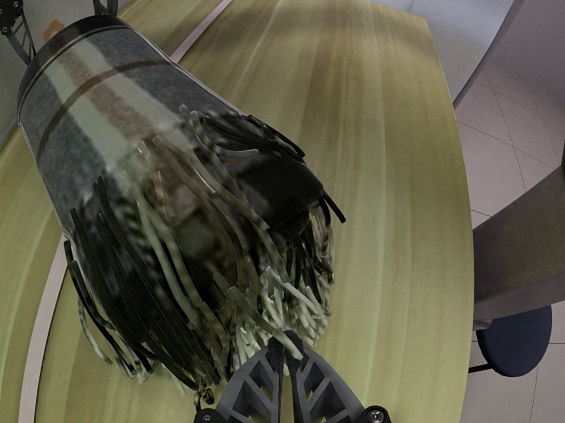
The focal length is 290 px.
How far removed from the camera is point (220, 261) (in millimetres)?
105

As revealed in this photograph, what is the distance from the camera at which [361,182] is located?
0.856 feet

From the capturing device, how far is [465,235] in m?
0.25

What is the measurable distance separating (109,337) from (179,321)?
0.06m

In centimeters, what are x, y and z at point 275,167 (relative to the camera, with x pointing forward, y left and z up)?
(13.3, 0.3, 2.1)

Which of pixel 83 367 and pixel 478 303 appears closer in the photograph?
pixel 83 367

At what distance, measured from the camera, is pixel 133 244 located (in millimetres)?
101

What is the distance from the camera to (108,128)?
0.12m

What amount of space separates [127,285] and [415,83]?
1.318ft

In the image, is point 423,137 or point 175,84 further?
point 423,137

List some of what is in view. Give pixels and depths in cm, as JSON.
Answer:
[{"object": "pink ribbon", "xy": [57, 274], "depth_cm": 19.3}]

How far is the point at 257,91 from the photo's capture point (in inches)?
11.91

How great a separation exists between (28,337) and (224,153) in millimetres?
248

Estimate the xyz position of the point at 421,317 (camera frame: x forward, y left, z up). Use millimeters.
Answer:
(210, -116, -88)

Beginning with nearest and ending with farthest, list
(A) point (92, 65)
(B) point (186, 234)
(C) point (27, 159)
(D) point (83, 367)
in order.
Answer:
1. (B) point (186, 234)
2. (A) point (92, 65)
3. (D) point (83, 367)
4. (C) point (27, 159)

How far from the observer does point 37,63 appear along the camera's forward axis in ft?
0.50

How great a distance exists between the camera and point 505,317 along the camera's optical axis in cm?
49.5

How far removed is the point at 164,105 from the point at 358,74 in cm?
28.7
